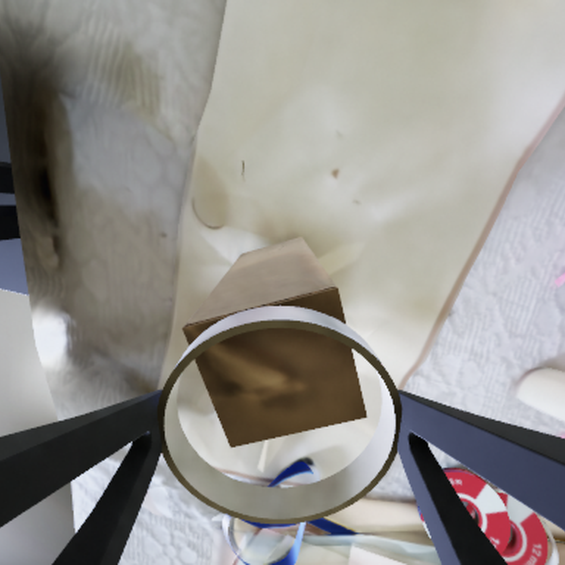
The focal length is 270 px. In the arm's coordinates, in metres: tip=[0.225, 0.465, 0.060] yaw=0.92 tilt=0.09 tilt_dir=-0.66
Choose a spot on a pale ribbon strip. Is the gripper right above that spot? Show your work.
Pale ribbon strip: pixel (417, 548)
Where the gripper would land: (279, 378)
Offset right in the image ≈ 0.174 m
Offset up in the image ≈ -0.353 m
Image right, in the arm's axes = (cos(yaw), sin(yaw)) = (cos(0.92), sin(0.92)) = (0.606, 0.796)
Image up, in the arm's axes = (-sin(yaw), cos(yaw)) = (-0.796, 0.606)
Move = offset right × image right + offset up × image up = 0.174 × (0.606, 0.796) + (-0.353) × (-0.796, 0.606) = (0.386, -0.075) m
New position = tip + move = (0.225, 0.465) + (0.386, -0.075) = (0.611, 0.390) m
Distance to move = √(0.386² + (-0.075)²) = 0.393 m
Lined up (within 0.02 m)? 0.393 ≥ 0.02, so no
